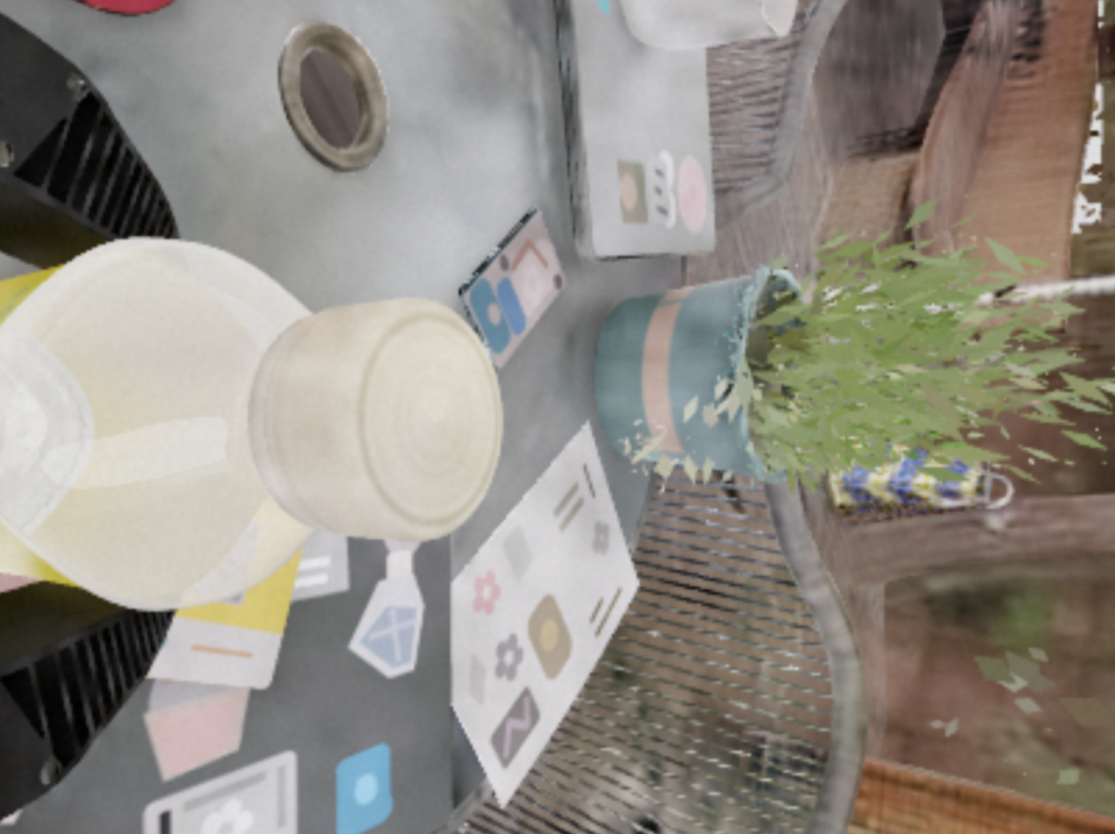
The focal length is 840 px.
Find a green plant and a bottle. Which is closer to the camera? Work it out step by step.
Green plant: pixel (763, 337), depth: about 59.1 cm
Bottle: pixel (145, 385), depth: about 11.1 cm
Comparison: 11.1 < 59.1
Answer: bottle
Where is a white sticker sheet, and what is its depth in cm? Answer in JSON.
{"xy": [526, 618], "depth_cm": 52.2}
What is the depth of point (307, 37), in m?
0.37
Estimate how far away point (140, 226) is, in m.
0.15
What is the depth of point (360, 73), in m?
0.40
